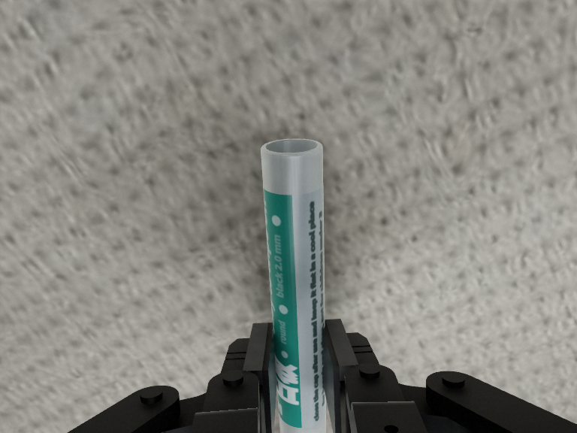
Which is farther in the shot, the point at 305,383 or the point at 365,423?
the point at 305,383

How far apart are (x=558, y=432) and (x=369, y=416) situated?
0.035m

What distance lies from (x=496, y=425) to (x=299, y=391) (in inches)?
2.76

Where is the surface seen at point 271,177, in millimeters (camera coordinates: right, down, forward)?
(-4, -10, 123)

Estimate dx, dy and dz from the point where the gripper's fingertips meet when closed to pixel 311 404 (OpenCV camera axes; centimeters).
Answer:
(0.4, 1.5, 0.1)

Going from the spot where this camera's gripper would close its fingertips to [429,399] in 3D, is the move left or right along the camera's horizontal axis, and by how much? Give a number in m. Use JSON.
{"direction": "right", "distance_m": 0.028}

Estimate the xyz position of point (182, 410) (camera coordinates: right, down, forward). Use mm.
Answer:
(-25, 45, 110)

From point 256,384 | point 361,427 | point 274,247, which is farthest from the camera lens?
point 274,247

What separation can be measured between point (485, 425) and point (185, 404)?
6.7cm

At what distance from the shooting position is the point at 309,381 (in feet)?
0.485

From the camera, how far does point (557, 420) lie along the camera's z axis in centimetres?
9.1

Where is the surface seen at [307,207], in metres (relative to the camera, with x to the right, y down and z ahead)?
(0.005, -0.002, 0.125)

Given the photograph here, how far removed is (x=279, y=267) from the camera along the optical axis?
0.133 meters

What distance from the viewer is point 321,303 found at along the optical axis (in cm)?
14.0

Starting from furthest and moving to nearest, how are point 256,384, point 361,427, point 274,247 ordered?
1. point 274,247
2. point 256,384
3. point 361,427

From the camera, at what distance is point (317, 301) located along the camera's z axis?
0.453 feet

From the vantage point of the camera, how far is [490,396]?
3.96 inches

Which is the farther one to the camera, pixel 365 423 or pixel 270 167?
pixel 270 167

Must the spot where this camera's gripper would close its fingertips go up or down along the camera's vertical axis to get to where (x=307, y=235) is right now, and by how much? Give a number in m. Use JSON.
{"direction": "up", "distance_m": 0.040}

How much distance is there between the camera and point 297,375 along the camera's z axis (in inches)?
5.76

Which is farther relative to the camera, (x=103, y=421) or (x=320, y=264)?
(x=320, y=264)

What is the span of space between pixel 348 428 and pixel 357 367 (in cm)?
1.4

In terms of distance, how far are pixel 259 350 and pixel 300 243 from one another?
32 mm

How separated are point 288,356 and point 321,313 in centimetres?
1.7

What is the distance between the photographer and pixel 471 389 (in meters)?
0.104

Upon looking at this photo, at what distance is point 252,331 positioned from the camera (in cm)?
14.6

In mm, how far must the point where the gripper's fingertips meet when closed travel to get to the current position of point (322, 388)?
13
